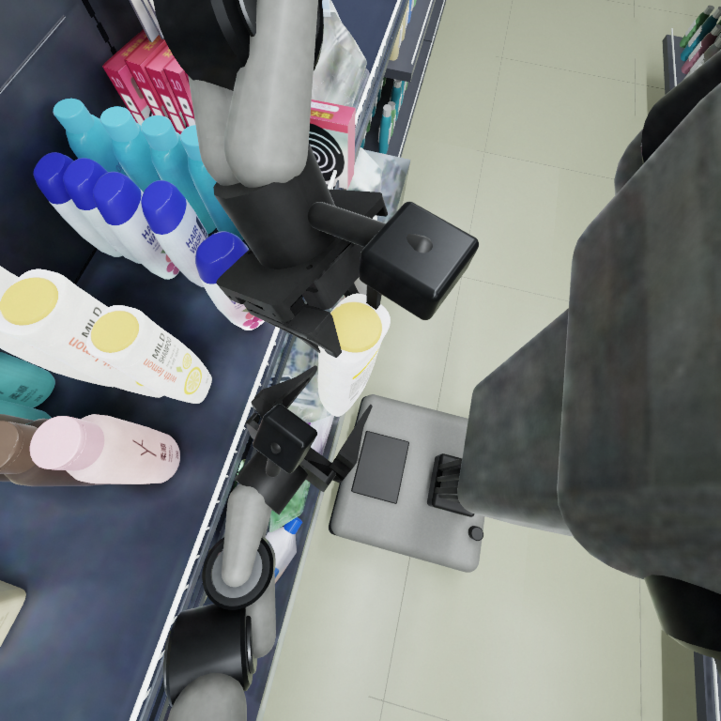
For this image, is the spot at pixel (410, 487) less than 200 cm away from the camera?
Yes
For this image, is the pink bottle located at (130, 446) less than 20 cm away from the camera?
No
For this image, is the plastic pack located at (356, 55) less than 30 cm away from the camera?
No
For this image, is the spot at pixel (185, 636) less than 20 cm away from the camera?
No
